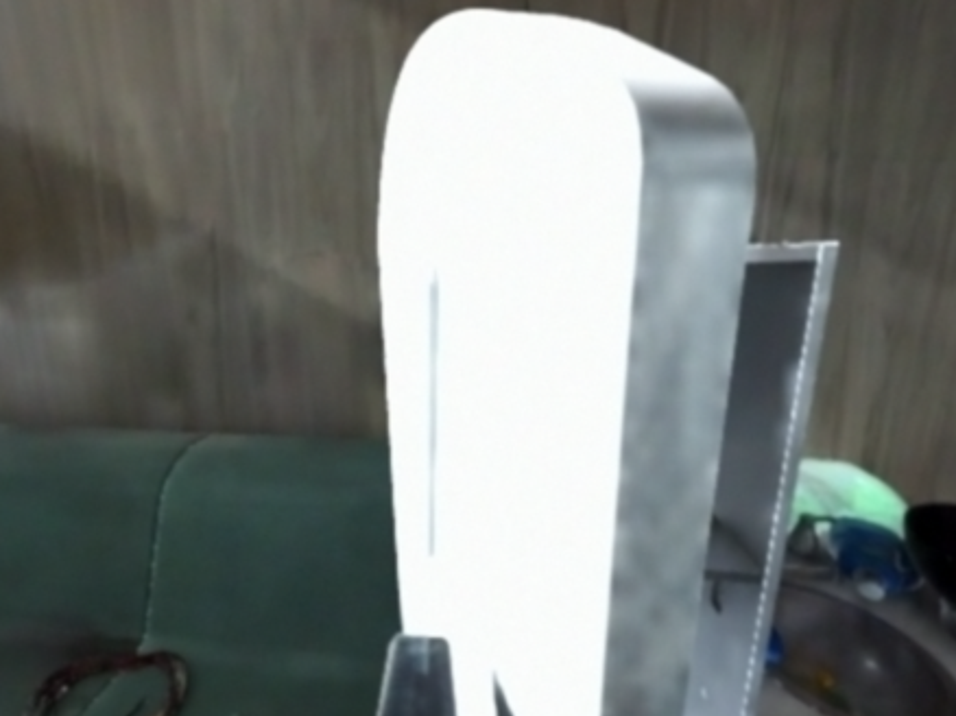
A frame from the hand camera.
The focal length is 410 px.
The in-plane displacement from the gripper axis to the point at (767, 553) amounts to 0.23 meters right and 0.06 meters down.
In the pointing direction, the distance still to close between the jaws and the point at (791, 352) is 0.18 meters.
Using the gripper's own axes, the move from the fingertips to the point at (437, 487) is 0.00 meters right, 0.03 meters up and 0.04 meters forward.
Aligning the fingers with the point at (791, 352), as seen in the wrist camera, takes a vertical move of 0.08 meters up.
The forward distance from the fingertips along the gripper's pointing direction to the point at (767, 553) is 0.22 meters.
